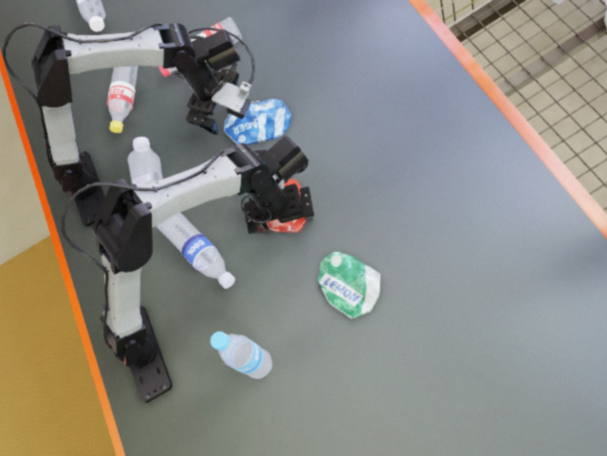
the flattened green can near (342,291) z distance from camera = 130 cm
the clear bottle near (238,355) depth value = 116 cm
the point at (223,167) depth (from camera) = 113 cm
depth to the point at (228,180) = 113 cm
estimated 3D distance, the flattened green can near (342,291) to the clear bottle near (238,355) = 26 cm
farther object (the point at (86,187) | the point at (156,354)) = The point at (156,354)
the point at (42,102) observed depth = 127 cm
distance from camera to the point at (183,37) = 130 cm
